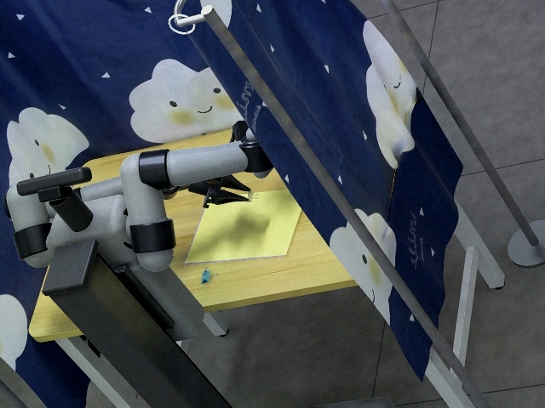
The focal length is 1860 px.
The spot at (93, 332) sits 4.10 meters from the camera.
In camera coordinates, the spot at (356, 48) has a depth of 4.38 meters.
Measured point to point, the spot at (356, 48) and the spot at (324, 220) are 0.52 meters apart.
From the spot at (456, 87) to the spot at (66, 291) it is 2.08 meters.
The spot at (375, 19) and the spot at (93, 332) sit about 2.34 meters from each other.
The range from the camera to the spot at (375, 19) is 6.13 meters.
